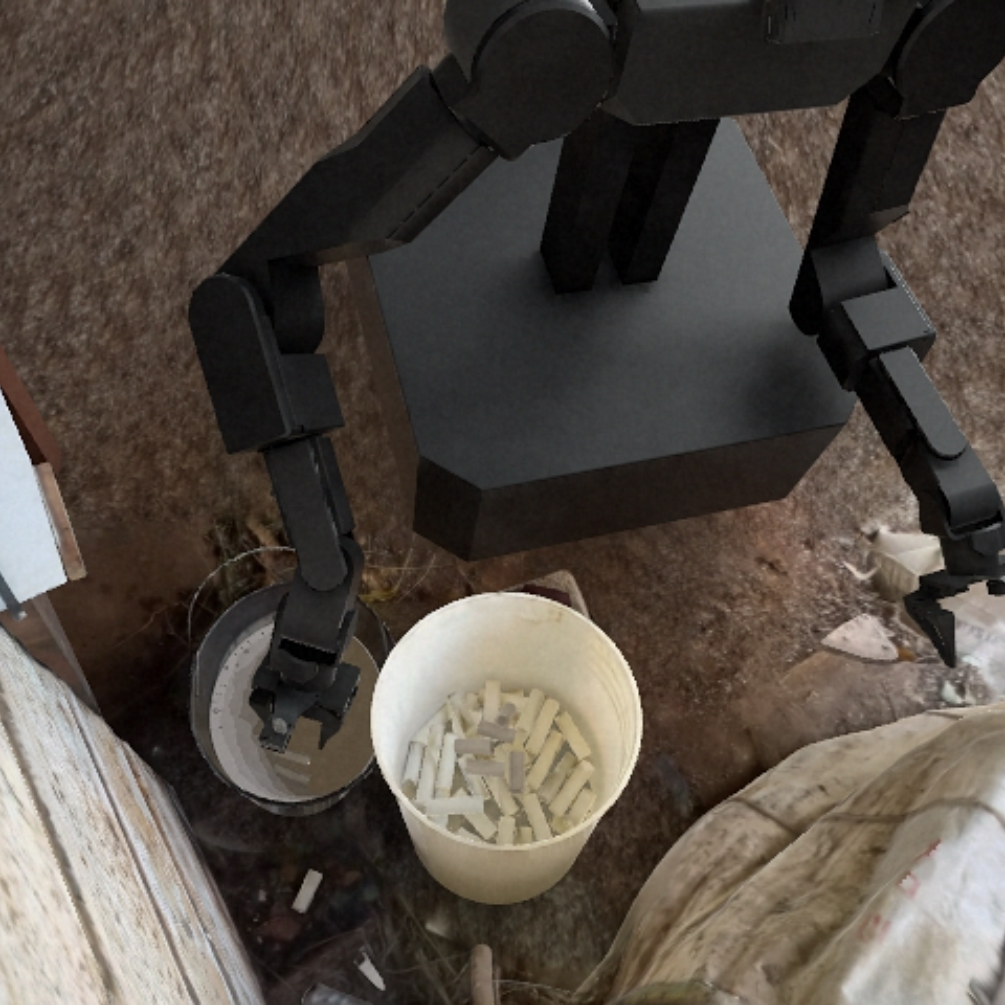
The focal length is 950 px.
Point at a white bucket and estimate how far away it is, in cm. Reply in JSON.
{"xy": [413, 685], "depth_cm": 102.6}
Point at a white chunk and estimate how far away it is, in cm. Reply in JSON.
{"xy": [857, 639], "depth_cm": 132.6}
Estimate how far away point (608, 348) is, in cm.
122.0
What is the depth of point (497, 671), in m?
1.11
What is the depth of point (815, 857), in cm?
93.3
